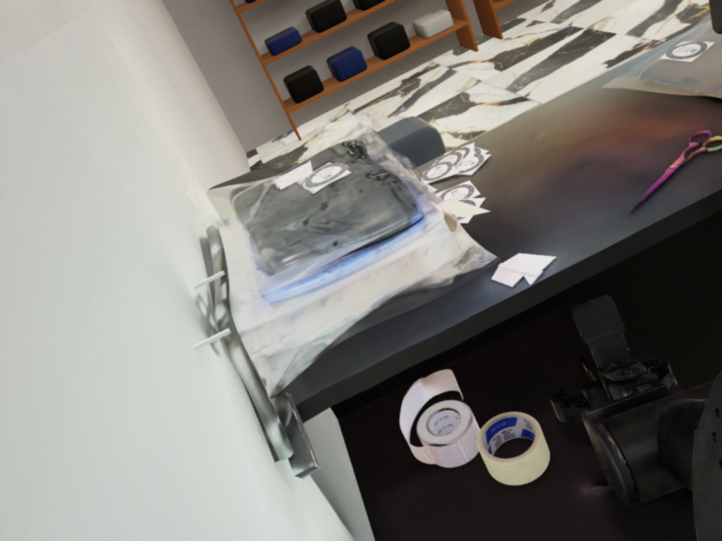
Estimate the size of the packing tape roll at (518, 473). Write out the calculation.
True span ≈ 10.2 cm
Edges: (499, 414), (527, 483)
Apparent span = sqrt((527 - 499)^2 + (483 - 414)^2) = 74 px
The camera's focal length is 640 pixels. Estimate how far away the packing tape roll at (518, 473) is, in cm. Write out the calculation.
Depth = focal length * true span / apparent span = 640 * 10.2 / 74 = 88.2 cm
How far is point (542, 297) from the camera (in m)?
0.68
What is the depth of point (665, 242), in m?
1.13
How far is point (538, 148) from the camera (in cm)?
90.5
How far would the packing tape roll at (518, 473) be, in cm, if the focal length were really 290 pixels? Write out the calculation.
Depth = focal length * true span / apparent span = 290 * 10.2 / 74 = 40.0 cm
